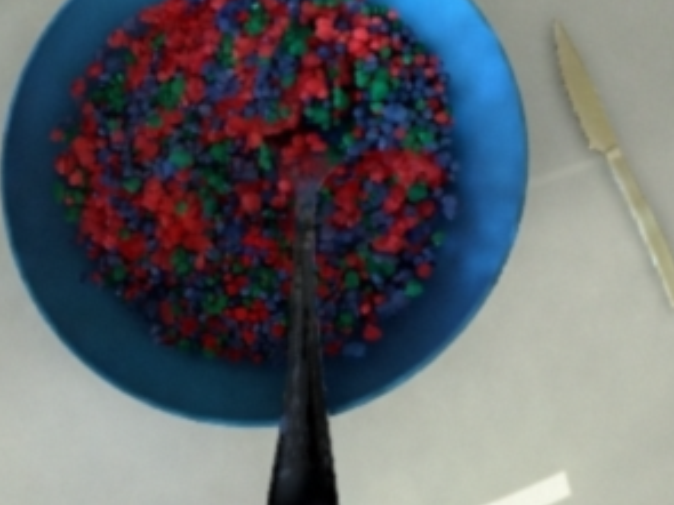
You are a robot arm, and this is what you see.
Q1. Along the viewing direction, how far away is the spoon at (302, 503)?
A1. Estimated at 13.5 cm.

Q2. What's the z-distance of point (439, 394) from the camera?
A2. Maybe 21.5 cm.

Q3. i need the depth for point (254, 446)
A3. Around 21.5 cm.

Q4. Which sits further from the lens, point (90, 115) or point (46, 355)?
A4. Point (46, 355) is the more distant one.

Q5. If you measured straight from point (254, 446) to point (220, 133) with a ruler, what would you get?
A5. approx 13.0 cm

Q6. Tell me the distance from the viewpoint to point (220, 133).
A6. Point (220, 133) sits about 19.8 cm away.

